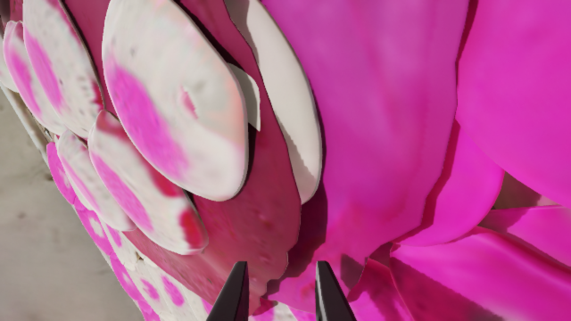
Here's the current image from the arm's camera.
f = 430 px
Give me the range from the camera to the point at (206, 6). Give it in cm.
Somewhere near 11.8 cm.
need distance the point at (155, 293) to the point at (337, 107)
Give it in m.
Looks like 0.360 m.
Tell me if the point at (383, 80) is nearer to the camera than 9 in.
Yep.
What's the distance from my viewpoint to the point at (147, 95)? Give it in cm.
About 13.5 cm.
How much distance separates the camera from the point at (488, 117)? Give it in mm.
About 86 mm from the camera.
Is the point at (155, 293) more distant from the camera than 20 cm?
Yep.
